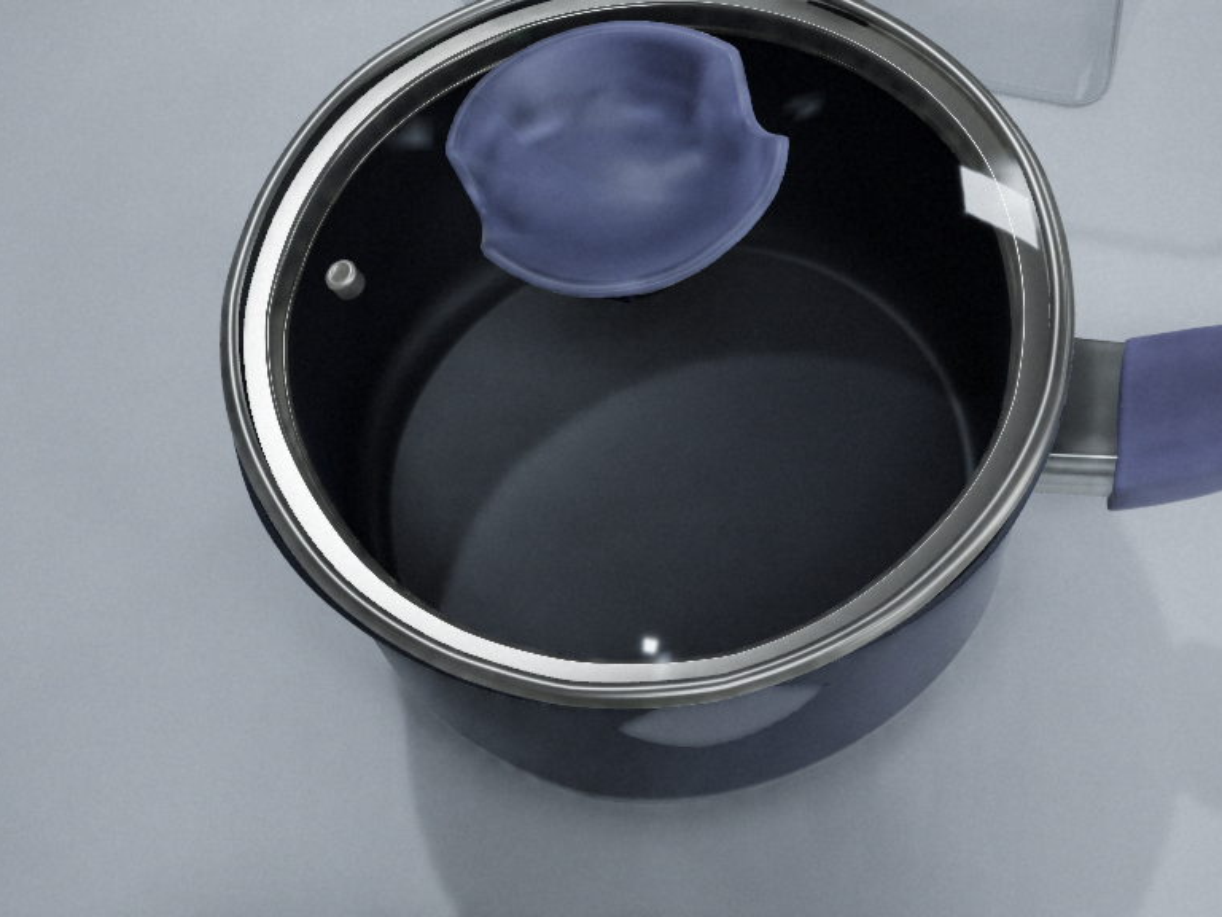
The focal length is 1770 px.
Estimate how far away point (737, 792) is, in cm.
38.1
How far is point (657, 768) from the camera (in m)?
0.363
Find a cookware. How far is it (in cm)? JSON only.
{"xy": [705, 459], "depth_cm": 31.5}
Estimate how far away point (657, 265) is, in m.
0.298
